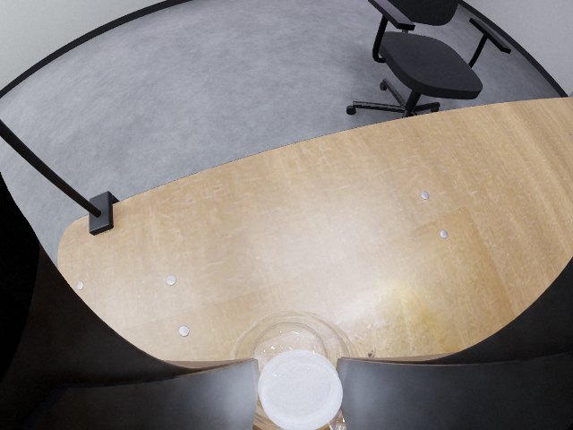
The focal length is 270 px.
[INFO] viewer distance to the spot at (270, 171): 14 in.
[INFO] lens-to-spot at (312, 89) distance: 58 in.
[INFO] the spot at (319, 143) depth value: 15 in.
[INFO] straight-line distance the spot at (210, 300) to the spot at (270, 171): 7 in.
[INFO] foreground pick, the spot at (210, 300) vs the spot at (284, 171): The spot at (210, 300).
